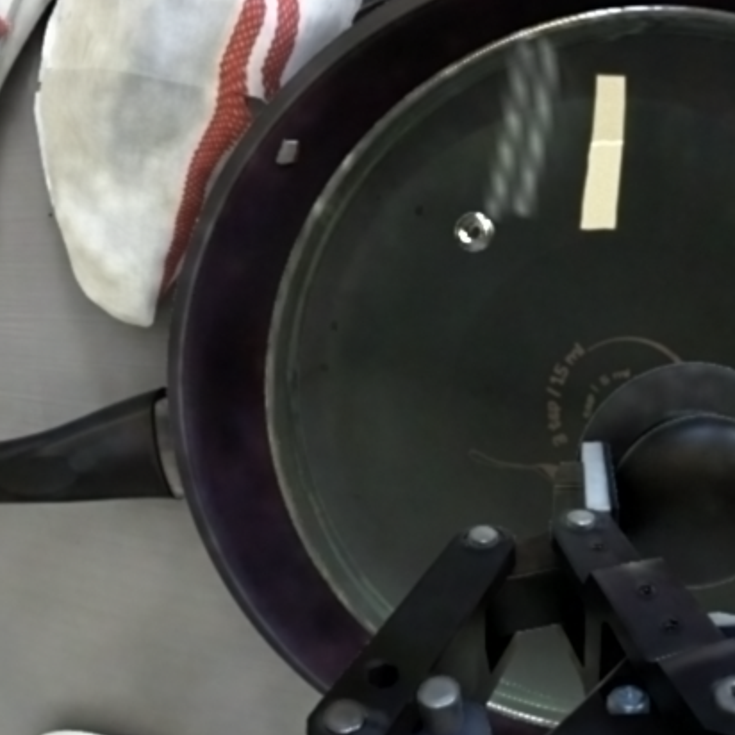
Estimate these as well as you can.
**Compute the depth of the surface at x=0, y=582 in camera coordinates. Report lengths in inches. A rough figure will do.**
14 inches.

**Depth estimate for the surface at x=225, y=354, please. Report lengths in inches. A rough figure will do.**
9 inches.

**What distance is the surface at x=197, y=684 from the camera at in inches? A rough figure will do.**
13 inches.

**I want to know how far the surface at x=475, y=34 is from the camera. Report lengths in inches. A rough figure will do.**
8 inches.

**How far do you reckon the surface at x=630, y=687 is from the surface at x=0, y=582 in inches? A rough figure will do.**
16 inches.

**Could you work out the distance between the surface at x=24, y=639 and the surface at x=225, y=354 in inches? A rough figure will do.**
11 inches.

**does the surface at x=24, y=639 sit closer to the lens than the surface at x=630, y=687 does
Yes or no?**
No.

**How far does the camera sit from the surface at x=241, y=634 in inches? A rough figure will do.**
12 inches.

